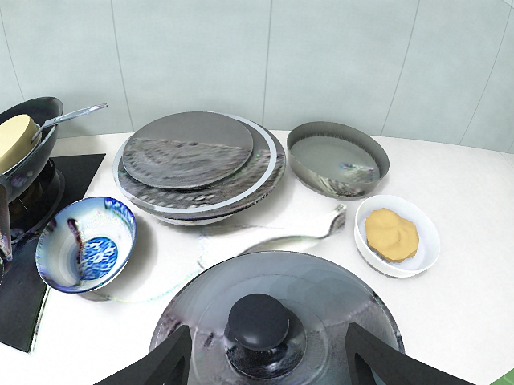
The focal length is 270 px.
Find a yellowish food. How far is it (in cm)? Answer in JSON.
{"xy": [386, 225], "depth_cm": 37.0}
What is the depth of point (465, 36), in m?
0.408
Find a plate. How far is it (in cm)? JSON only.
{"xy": [161, 157], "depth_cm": 37.9}
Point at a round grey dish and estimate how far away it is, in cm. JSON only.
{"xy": [263, 133], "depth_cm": 45.4}
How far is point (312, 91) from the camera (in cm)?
52.8
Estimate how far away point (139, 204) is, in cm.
32.1
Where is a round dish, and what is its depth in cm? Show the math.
Position in the image: (309, 149)
Opposite edges: (286, 142), (385, 175)
Size in pixels = √((385 - 286)² + (175 - 142)²) = 104 px
Physical size ≈ 19.9 cm
Depth = focal length × physical size / size in pixels = 270 × 19.9 / 104 = 51.7 cm
